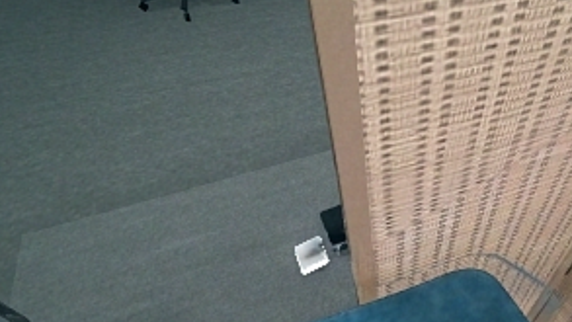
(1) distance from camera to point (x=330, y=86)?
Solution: 13.0in
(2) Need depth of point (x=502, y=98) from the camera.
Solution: 14.2in
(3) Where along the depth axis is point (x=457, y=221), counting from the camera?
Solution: 19.4in
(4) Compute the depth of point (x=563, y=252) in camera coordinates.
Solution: 25.3in
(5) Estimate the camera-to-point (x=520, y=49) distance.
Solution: 12.8in
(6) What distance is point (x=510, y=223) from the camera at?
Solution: 20.8in
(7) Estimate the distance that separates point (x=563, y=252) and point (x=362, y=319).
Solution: 19.3in
